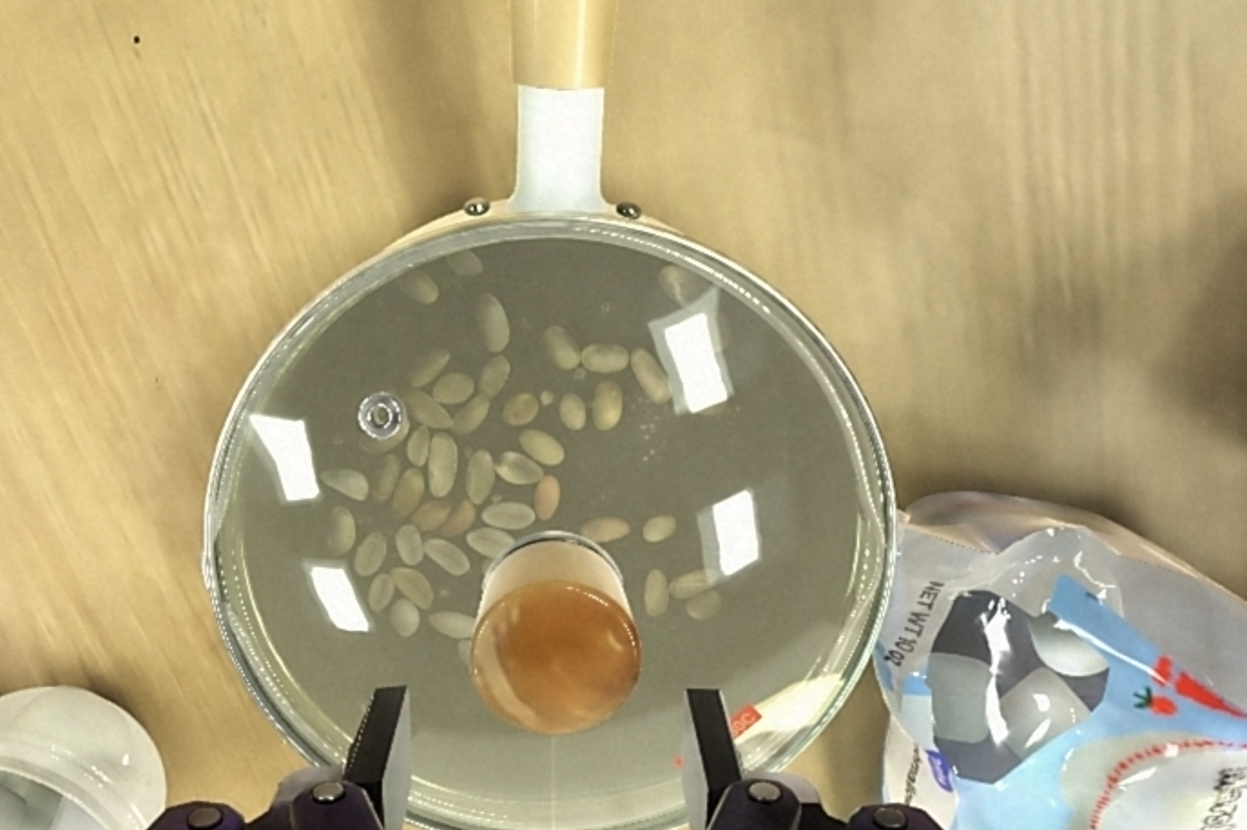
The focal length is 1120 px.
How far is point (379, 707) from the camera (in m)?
0.207
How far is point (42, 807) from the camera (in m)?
0.367
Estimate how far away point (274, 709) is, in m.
0.296
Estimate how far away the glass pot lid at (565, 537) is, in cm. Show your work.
Real span ≈ 16.8 cm
Opposite edges: (262, 352), (839, 706)
Span in the image = √((839 − 262)² + (706 − 352)²) = 677 px
Distance from the camera = focal length × real span ÷ span in the image = 1120 × 16.8 ÷ 677 = 27.8 cm
